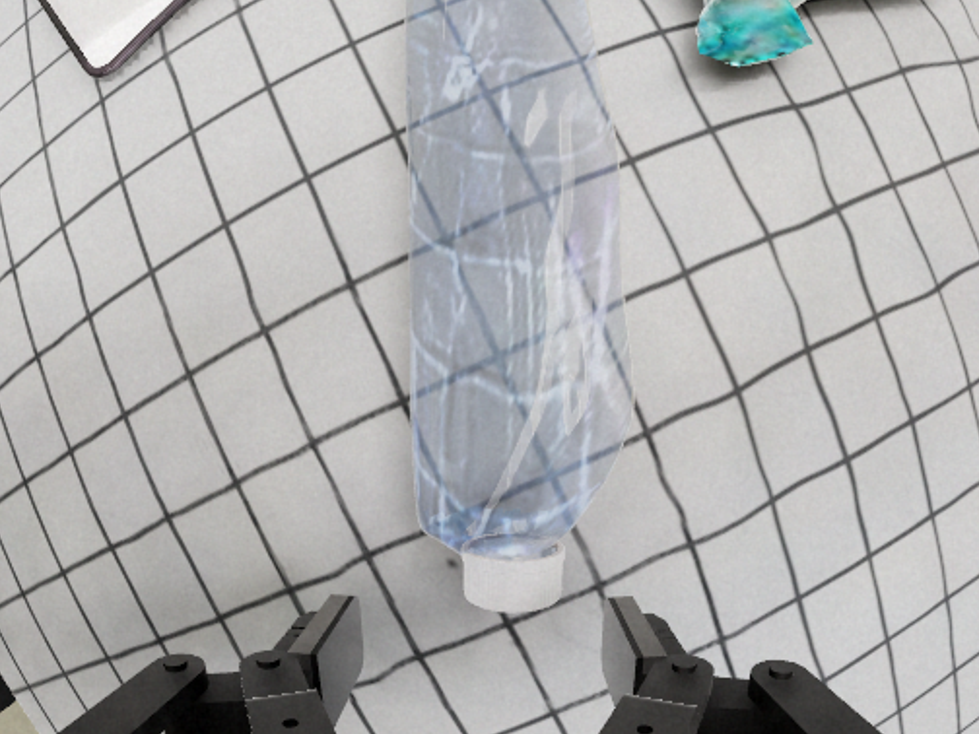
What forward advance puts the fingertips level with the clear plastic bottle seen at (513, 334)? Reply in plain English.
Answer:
3.0 cm or so.
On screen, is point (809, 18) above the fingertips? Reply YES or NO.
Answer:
YES.
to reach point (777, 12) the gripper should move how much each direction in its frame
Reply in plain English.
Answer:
11.1 cm to the right, 20.8 cm up and 4.4 cm forward in the gripper frame.
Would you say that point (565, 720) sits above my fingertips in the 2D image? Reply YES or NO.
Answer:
NO.
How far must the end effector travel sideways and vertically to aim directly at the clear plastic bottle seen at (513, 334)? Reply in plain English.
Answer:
0.9 cm to the right and 7.8 cm up, roughly.
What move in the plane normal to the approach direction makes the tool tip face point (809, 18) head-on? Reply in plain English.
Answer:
It needs 14.2 cm to the right and 22.9 cm up.
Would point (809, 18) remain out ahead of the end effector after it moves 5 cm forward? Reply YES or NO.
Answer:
YES
